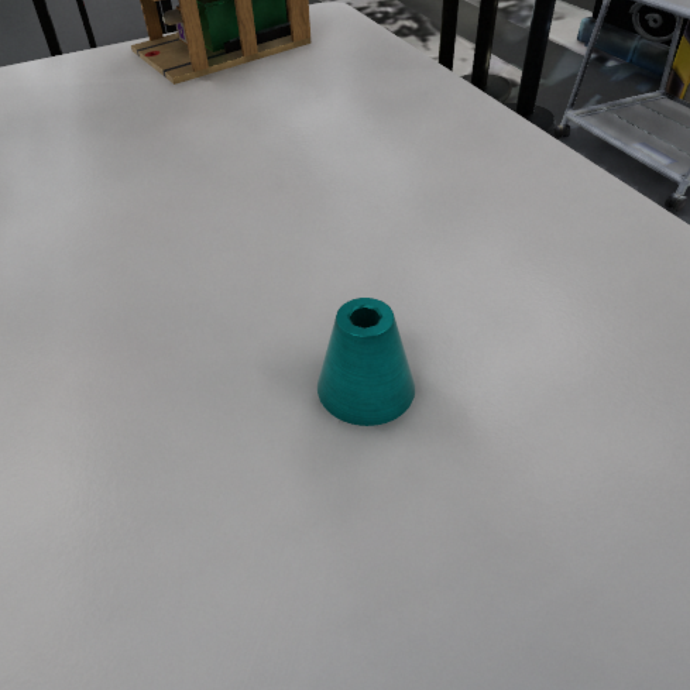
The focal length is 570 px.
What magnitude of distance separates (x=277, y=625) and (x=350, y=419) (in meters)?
0.097

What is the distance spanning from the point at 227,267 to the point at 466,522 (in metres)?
0.219

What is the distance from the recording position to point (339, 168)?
0.458 metres

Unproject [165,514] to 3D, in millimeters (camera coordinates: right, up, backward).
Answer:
(-81, -75, -249)

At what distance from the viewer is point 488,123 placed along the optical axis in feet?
1.642

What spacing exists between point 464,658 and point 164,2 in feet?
5.426

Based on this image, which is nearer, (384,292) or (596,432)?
(596,432)

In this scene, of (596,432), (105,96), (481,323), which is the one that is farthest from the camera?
(105,96)

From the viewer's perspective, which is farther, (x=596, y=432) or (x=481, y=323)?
(x=481, y=323)

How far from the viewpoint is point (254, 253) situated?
38.2 cm

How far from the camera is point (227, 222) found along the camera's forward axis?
41.0 centimetres

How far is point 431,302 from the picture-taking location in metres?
0.342

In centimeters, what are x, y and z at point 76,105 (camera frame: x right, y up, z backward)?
(-29.9, 26.9, -58.7)

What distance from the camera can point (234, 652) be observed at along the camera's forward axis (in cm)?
21.2

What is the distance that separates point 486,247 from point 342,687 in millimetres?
267

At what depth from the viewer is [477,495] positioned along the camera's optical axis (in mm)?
256

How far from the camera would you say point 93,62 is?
68.3 centimetres
